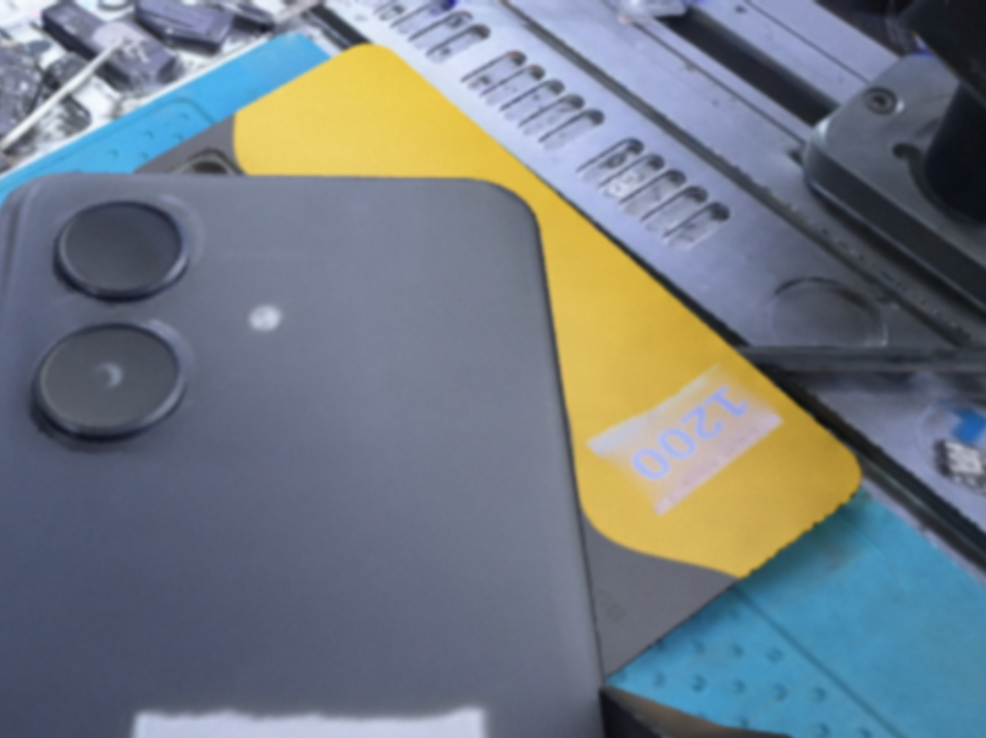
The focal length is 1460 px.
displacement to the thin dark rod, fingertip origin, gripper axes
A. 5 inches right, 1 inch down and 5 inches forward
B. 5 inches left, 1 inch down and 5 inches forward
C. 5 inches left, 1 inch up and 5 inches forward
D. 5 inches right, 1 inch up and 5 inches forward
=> D.
